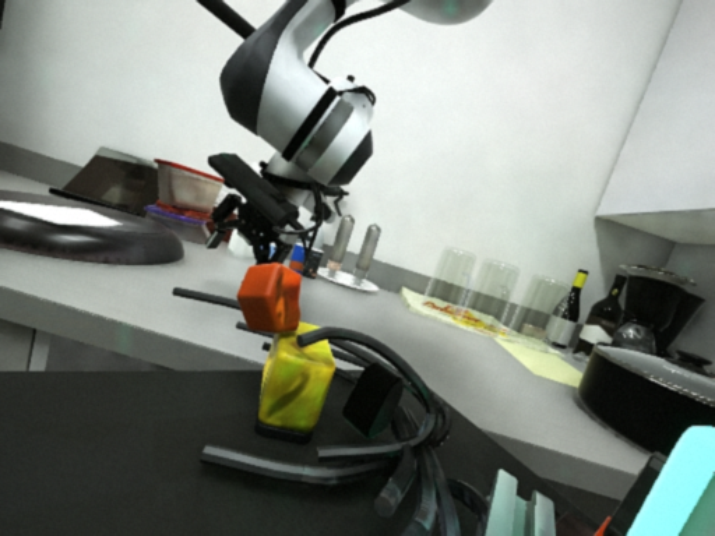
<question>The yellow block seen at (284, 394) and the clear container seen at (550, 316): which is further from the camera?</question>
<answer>the clear container</answer>
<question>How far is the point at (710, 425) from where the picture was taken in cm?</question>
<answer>40.0 cm</answer>
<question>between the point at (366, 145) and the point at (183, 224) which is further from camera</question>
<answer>the point at (183, 224)</answer>
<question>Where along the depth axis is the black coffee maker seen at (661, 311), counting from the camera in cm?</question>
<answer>96.7 cm</answer>
